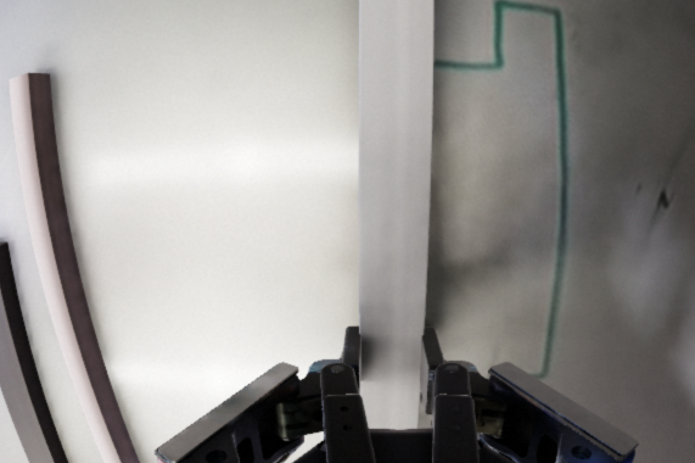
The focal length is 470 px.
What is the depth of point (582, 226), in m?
0.20
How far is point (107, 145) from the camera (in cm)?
18.7
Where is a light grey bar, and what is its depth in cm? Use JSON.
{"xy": [397, 378], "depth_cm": 19.9}
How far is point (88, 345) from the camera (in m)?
0.21
